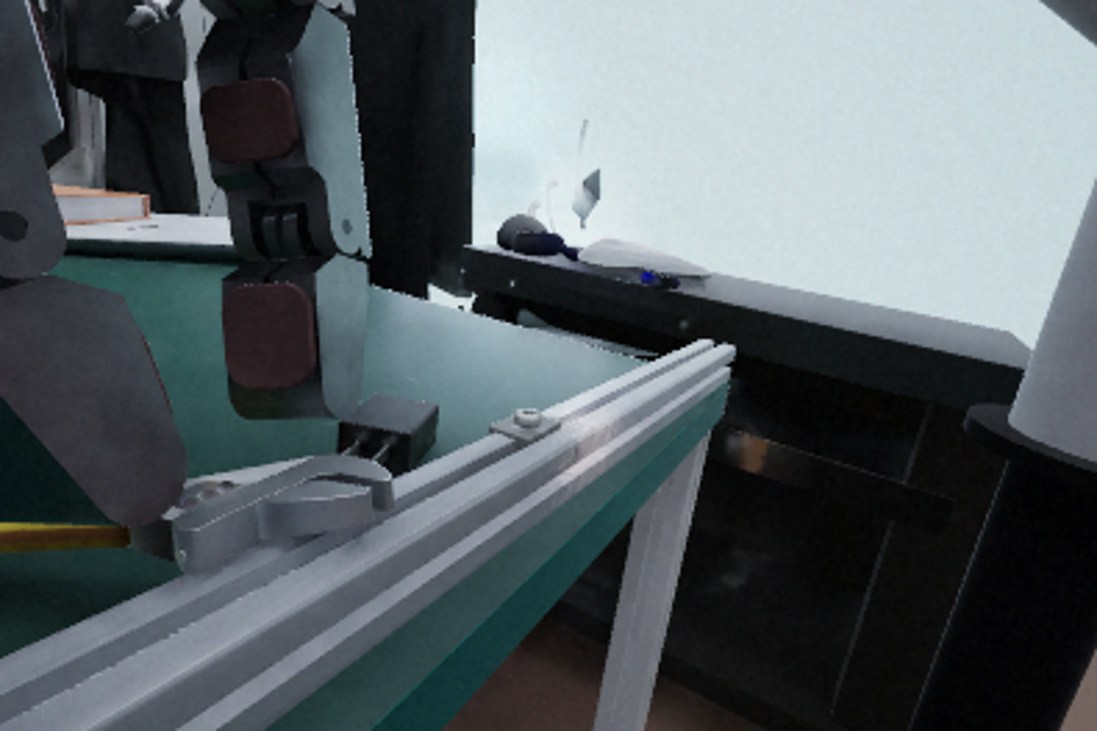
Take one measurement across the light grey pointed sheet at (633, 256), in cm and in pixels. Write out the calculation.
Actual size ~ 21.2 cm
Edge pixels: (580, 251), (699, 264)
Size in the image = sqrt((699 - 580)**2 + (264 - 251)**2) = 120 px
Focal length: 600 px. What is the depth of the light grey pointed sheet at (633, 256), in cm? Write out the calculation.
Depth = focal length * actual size / size in the image = 600 * 21.2 / 120 = 106.0 cm
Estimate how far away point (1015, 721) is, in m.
0.498
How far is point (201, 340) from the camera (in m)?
0.397
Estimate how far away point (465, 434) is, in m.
0.315
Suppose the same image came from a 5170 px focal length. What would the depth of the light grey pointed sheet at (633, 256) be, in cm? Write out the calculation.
Depth = focal length * actual size / size in the image = 5170 * 21.2 / 120 = 913.4 cm
